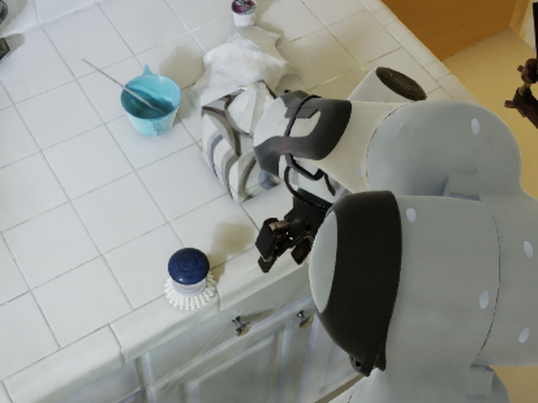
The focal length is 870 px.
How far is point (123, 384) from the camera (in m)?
1.330
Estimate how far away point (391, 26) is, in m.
1.626
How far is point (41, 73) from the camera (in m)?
1.509
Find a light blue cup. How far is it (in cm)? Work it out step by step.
Pixel: (140, 115)
Opposite edges: (128, 82), (173, 121)
Size in the image = √((173 − 128)² + (121 − 82)²) = 60 px
True size ≈ 9.9 cm
Depth = focal length × true size / size in the image = 870 × 9.9 / 60 = 143.6 cm
